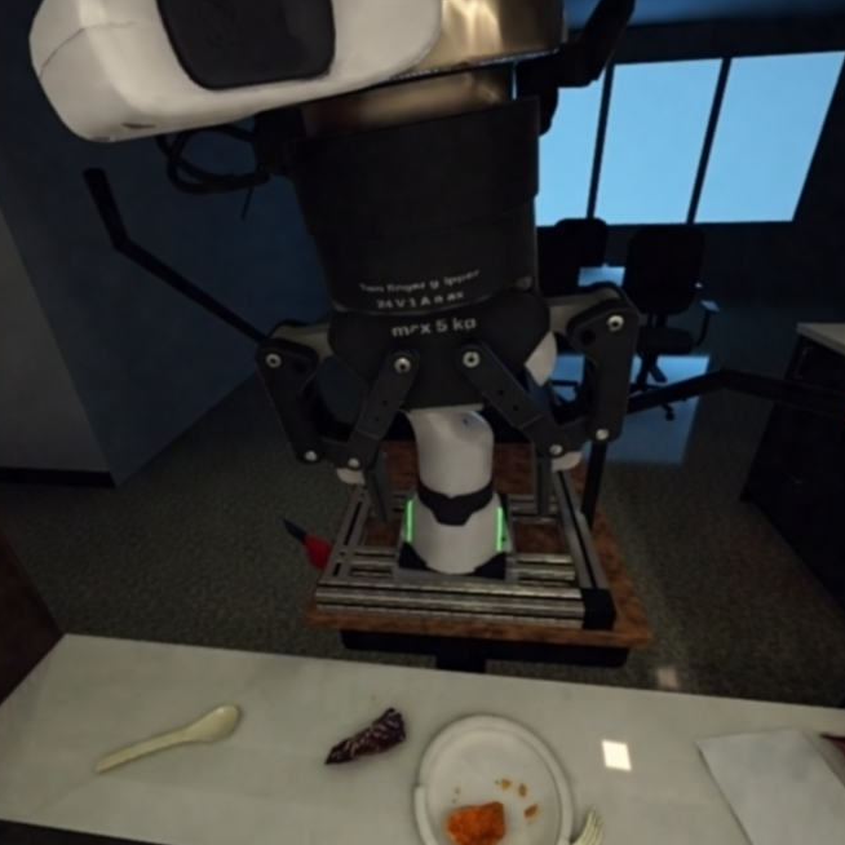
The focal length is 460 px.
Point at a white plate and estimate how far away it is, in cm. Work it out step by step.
Position in the image: (520, 779)
Edges: (425, 843), (563, 774)
Size in the image = sqrt((563 - 425)^2 + (843 - 774)^2) = 154 px
Actual size: about 14.9 cm
Distance from the camera = focal length * actual size / size in the image = 460 * 14.9 / 154 = 44.5 cm
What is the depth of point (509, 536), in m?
0.772
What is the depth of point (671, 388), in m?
0.626
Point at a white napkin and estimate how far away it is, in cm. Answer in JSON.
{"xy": [806, 812], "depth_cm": 44.0}
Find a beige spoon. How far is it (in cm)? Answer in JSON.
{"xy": [206, 725], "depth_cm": 52.5}
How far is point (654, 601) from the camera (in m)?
1.733
